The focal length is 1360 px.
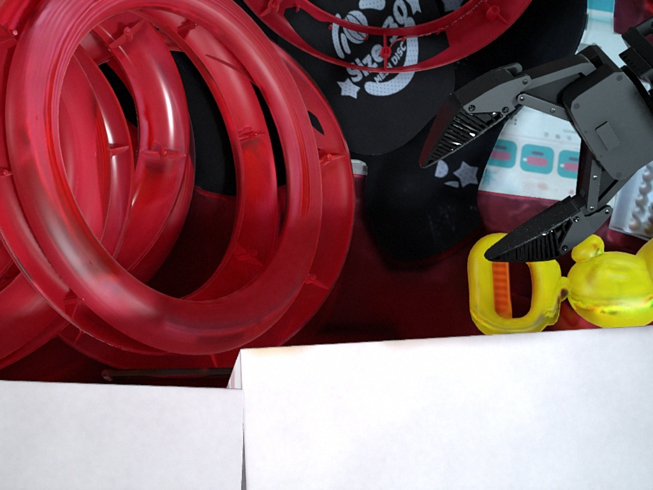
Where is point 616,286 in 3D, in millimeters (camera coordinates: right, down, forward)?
(237, 34, 1113)

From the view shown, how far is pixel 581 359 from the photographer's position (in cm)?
85.7

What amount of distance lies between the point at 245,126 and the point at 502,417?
15.75 inches

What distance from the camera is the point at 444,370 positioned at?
847 millimetres

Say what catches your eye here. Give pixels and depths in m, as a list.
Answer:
- red ring (36,163): 0.920 m
- thin dark rod (117,374): 1.029 m

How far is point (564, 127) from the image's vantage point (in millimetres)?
1185

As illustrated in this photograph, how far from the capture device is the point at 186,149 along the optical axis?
1050mm

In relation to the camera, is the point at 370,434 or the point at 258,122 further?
the point at 258,122

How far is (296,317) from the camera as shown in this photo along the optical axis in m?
1.12

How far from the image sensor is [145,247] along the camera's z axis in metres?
1.04

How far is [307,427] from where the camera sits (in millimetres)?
832

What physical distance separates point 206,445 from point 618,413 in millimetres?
258

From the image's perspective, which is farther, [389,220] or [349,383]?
[389,220]

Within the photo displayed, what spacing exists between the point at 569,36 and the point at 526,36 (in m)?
0.04

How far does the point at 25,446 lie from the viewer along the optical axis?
811 mm

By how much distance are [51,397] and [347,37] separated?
0.47 metres

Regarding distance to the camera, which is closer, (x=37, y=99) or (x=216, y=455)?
(x=216, y=455)

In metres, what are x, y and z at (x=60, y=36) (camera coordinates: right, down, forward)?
(-0.186, -0.146, 0.954)
